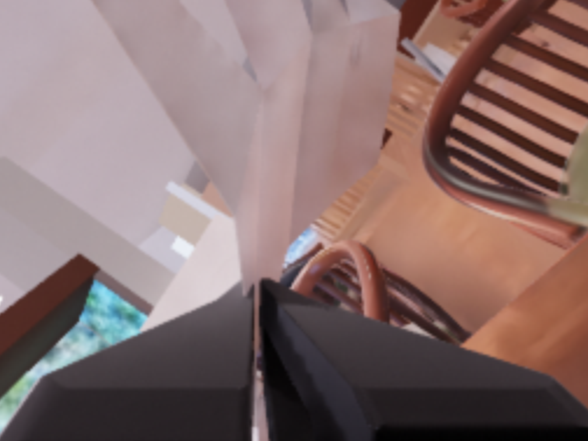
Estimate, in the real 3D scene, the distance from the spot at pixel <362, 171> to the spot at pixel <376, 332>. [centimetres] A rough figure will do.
36 cm
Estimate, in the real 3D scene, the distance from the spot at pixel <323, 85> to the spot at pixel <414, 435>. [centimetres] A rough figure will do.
25 cm
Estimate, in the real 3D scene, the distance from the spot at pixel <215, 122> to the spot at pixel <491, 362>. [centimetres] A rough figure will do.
5 cm
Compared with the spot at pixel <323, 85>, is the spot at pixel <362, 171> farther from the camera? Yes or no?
Yes
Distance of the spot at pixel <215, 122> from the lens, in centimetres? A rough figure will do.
7 cm
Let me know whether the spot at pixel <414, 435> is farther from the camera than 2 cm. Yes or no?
Yes
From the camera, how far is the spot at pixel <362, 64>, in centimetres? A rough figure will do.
31 cm
